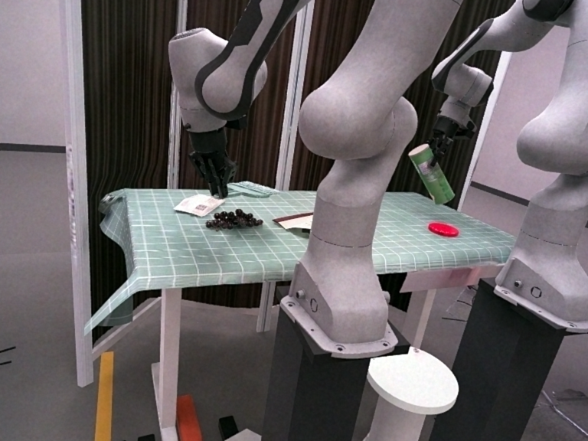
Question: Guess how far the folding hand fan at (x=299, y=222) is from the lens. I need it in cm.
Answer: 115.7 cm

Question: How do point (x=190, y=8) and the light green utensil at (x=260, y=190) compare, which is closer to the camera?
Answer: the light green utensil at (x=260, y=190)

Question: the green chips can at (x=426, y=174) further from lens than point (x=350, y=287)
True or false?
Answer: true

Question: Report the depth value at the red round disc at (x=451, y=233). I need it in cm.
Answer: 124.1 cm

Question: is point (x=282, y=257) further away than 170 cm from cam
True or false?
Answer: false

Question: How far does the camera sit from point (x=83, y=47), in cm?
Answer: 108.2 cm

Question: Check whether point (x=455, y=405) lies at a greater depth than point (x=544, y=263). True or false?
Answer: true

